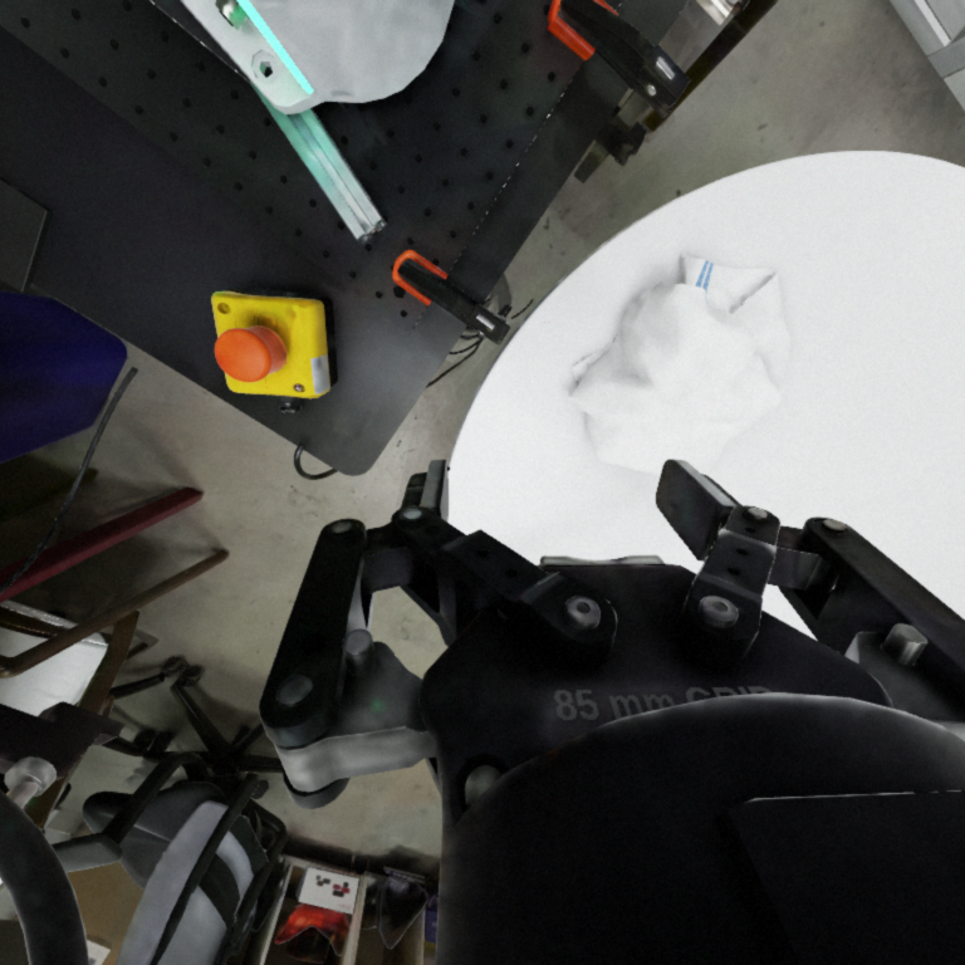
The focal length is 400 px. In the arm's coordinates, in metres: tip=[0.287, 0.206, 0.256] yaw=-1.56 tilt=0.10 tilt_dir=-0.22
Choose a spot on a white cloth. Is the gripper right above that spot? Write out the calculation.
White cloth: at (723, 326)
Where the gripper would land: (492, 370)
Offset right in the picture ≈ 0.204 m
Offset up in the picture ≈ 0.052 m
Picture right, in the arm's axes = (cos(yaw), sin(yaw)) = (cos(-1.56), sin(-1.56)) = (0.011, -1.000)
Picture up, in the arm's axes = (-sin(yaw), cos(yaw)) = (1.000, 0.011)
Move = offset right × picture right + offset up × picture up = 0.204 × (0.011, -1.000) + 0.052 × (1.000, 0.011) = (0.054, -0.203) m
Target = tip + move = (0.287, 0.206) + (0.054, -0.203) = (0.341, 0.003) m
Length of the move = √(0.054² + (-0.203)²) = 0.210 m
Lined up (within 0.02 m)? 0.210 ≥ 0.02, so no
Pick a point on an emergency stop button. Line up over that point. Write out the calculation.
Emergency stop button: at (295, 326)
Where the gripper would land: (492, 370)
Offset right in the picture ≈ -0.163 m
Offset up in the picture ≈ 0.050 m
Picture right, in the arm's axes = (cos(yaw), sin(yaw)) = (cos(-1.56), sin(-1.56)) = (0.011, -1.000)
Picture up, in the arm's axes = (-sin(yaw), cos(yaw)) = (1.000, 0.011)
Move = offset right × picture right + offset up × picture up = -0.163 × (0.011, -1.000) + 0.050 × (1.000, 0.011) = (0.048, 0.164) m
Target = tip + move = (0.287, 0.206) + (0.048, 0.164) = (0.335, 0.370) m
Length of the move = √(0.048² + 0.164²) = 0.171 m
Lined up already (within 0.02 m)? 0.171 ≥ 0.02, so no
